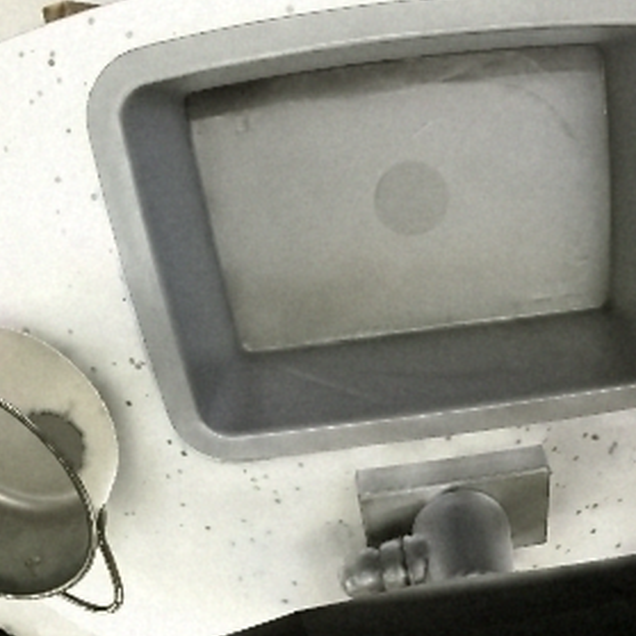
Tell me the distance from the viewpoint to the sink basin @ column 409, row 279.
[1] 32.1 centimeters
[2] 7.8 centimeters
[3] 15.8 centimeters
1

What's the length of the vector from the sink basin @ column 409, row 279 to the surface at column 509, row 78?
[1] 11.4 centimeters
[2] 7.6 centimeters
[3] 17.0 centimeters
1

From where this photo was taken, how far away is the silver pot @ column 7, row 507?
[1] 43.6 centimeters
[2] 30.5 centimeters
2

